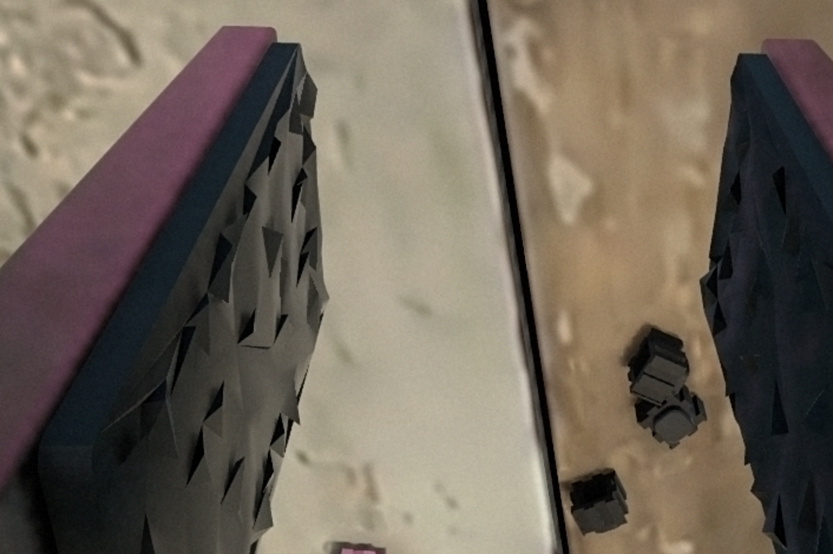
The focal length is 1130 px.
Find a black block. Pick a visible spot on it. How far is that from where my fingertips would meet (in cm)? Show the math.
Where the fingertips would meet: pixel (519, 184), depth ≈ 9.0 cm
Black block: pixel (668, 362), depth ≈ 16.4 cm
Ahead = object depth - fingertip depth = 16.4 - 9.0 = 7.4 cm
Right of the fingertips ≈ 1.9 cm
Down from the fingertips ≈ 1.0 cm
Distance = sqrt(ahead^2 + right^2 + down^2) = sqrt(7.4^2 + 1.9^2 + 1.0^2) = 7.7 cm
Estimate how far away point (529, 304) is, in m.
0.18
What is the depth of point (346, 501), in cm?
18.7
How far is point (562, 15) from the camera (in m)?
0.14
